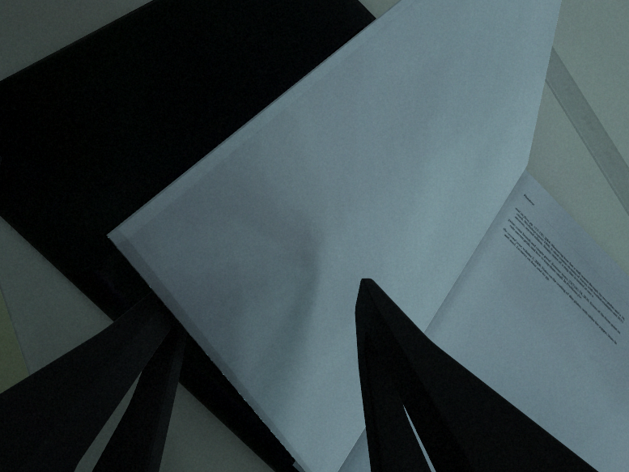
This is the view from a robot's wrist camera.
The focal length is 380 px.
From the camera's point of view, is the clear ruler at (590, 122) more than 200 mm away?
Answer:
Yes.
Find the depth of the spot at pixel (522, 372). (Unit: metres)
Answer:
The spot at pixel (522, 372) sits about 0.282 m away.
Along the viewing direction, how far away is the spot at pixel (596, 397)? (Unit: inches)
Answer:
Close to 11.9 in.
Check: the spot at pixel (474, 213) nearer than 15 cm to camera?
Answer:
No.
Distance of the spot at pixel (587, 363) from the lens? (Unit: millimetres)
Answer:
It's about 310 mm away.
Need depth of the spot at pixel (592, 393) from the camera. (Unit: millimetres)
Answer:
Roughly 303 mm from the viewpoint.
